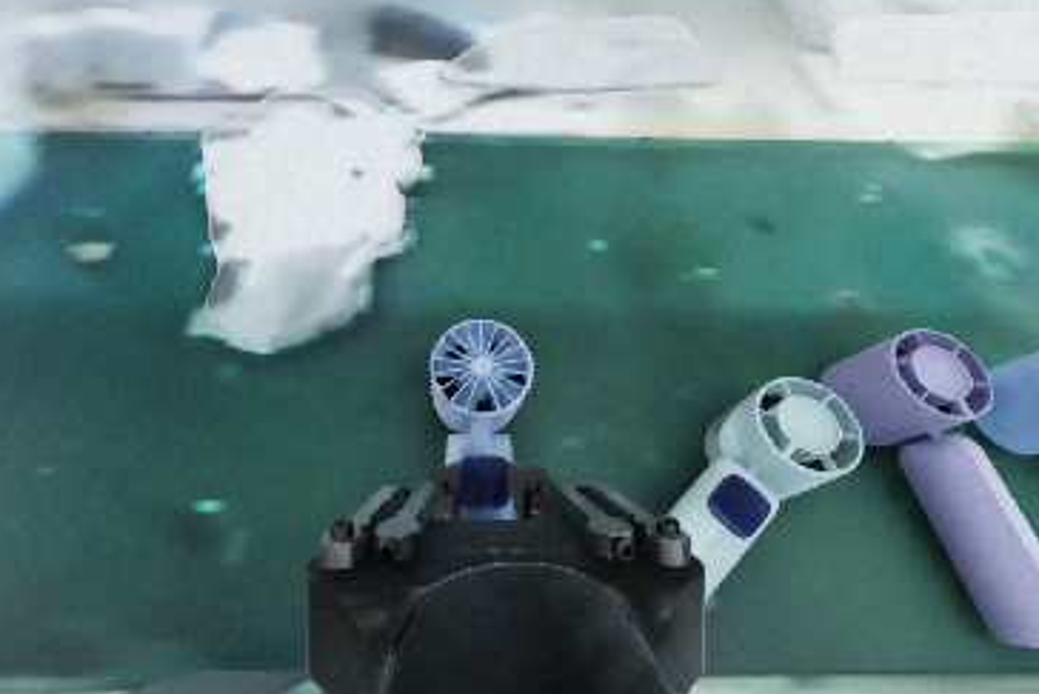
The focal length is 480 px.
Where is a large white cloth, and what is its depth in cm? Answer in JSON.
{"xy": [269, 192], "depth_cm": 34.6}
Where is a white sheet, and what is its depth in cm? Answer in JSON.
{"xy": [957, 64], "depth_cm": 48.3}
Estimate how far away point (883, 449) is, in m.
0.29
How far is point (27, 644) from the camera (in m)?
0.23
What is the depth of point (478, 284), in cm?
34.6
